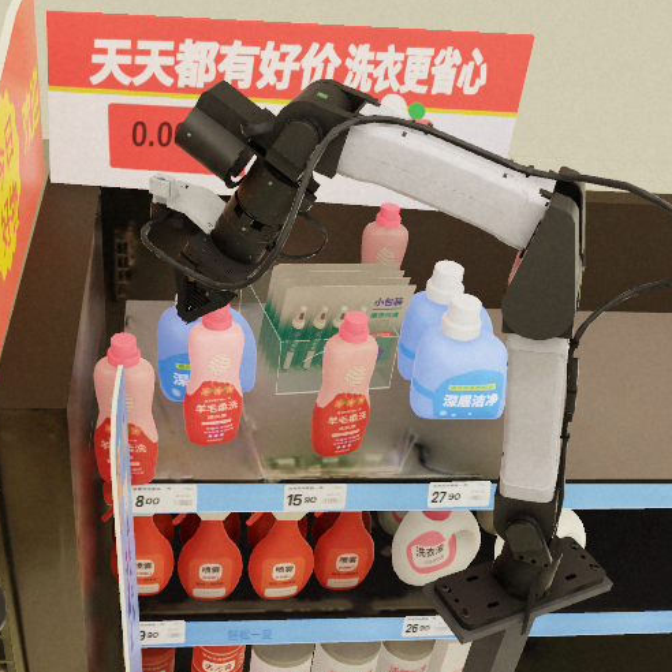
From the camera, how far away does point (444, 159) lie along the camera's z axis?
796mm

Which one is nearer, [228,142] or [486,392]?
[228,142]

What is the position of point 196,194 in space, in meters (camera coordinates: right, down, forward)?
(-0.141, -0.142, 0.933)

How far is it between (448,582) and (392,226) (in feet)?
1.86

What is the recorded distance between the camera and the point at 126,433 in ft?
3.38

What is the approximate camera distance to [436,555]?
1.32 m

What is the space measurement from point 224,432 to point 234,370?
0.313ft

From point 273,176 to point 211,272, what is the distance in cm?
11.7

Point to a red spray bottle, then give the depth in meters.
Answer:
(282, 567), 1.285 meters

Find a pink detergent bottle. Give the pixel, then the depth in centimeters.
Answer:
(224, 396), 114.8 centimeters

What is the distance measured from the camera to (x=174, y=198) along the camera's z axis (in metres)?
0.92

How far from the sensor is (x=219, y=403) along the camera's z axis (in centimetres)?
115.0

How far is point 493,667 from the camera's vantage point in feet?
3.54

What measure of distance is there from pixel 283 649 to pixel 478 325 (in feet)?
1.97

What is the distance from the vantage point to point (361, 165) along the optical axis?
81.3cm

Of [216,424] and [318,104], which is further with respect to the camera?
[216,424]

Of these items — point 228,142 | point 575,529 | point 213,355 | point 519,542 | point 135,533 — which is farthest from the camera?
point 575,529

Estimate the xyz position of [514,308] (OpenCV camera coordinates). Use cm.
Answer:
(15.6, -2.4, 81.9)

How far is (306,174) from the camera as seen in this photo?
762mm
